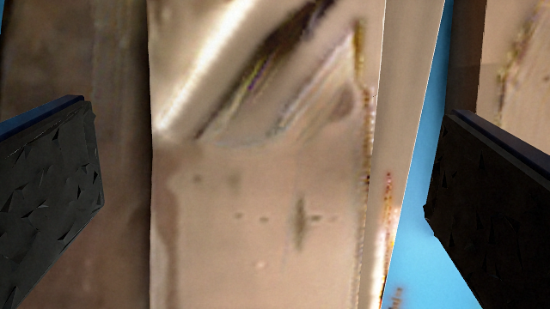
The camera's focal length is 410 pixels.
By my estimate, the surface at (179, 36) is 9.2 centimeters from the camera.
Of the two, the surface at (5, 281) and the surface at (270, 63), the farther is the surface at (270, 63).
The camera's distance to the surface at (53, 201) comes out to 7.2 centimeters.
Seen from the camera, the surface at (429, 139) lies at a depth of 14.5 centimeters.
